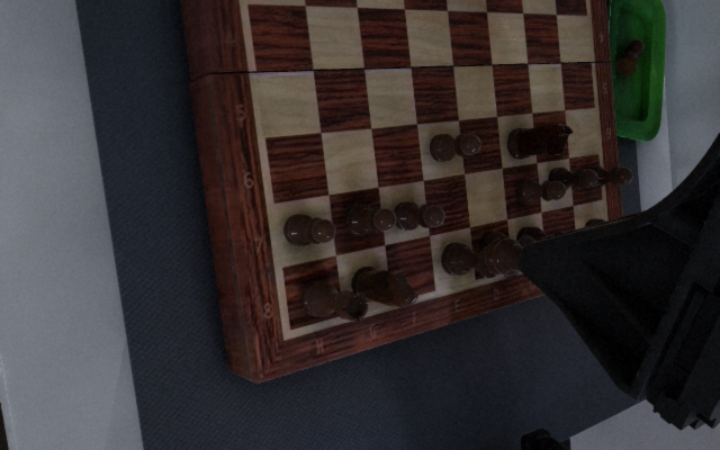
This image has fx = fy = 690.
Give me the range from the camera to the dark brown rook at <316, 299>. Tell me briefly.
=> Somewhere near 320 mm.
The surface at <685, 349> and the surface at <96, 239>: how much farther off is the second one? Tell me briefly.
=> 83 mm farther.
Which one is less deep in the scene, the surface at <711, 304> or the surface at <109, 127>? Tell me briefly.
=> The surface at <711, 304>, by the look of it.
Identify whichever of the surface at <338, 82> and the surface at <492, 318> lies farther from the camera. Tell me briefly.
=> The surface at <492, 318>, I'd say.
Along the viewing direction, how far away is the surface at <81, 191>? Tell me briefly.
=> Approximately 299 mm.
